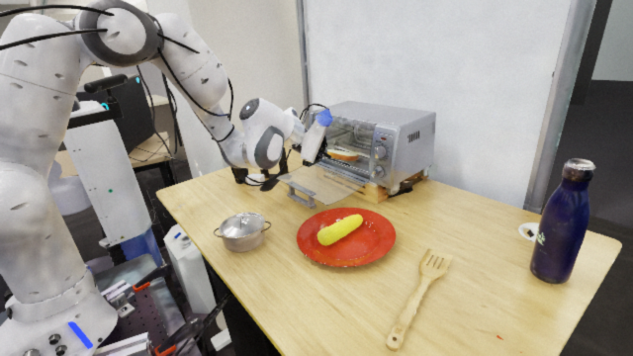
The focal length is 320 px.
The distance separating the bread slice @ column 354, row 156 and the red plate @ column 371, row 231 is roughly 326mm.
The distance separating the yellow corn @ column 322, row 236 and the silver metal pot @ column 238, row 246 is roughly 217mm.
The distance separating the spot at pixel column 615, row 302 and the gray toaster oven @ column 410, row 141 is roughly 1548mm.
